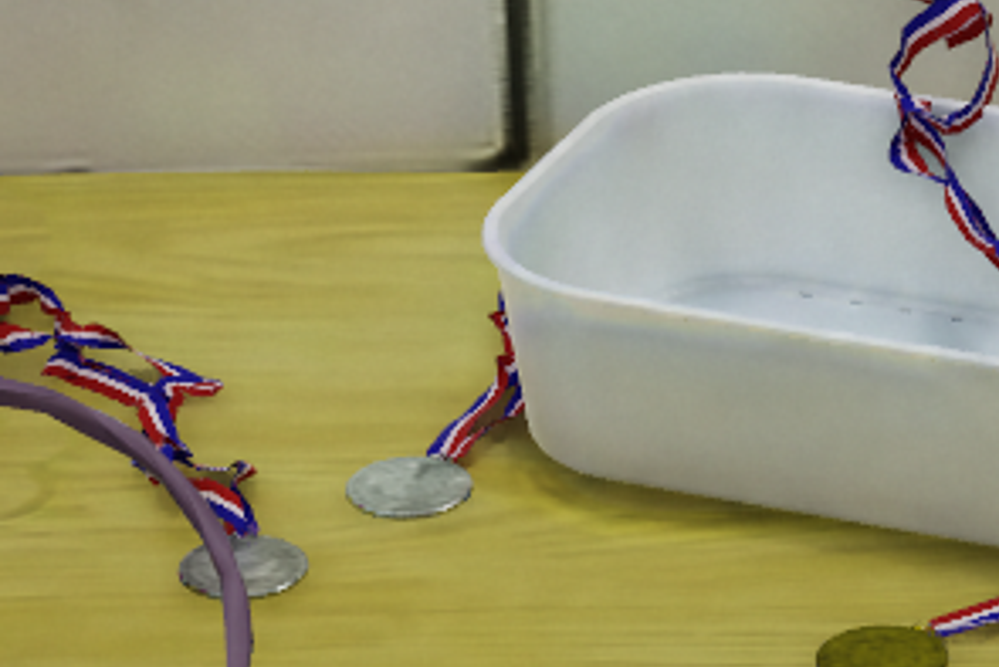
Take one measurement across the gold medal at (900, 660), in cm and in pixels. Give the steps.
Physical span ≈ 3.6 cm
Opposite edges: (816, 660), (947, 660)
Span in pixels = 947 − 816 = 131 px
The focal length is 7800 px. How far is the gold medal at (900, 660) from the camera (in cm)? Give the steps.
Distance from the camera = focal length × physical span / span in pixels = 7800 × 3.6 / 131 = 214.4 cm
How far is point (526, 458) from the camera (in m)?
2.271
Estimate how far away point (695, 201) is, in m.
2.362
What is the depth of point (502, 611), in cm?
218.5
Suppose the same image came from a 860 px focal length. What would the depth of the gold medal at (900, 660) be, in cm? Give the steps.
Distance from the camera = focal length × physical span / span in pixels = 860 × 3.6 / 131 = 23.6 cm
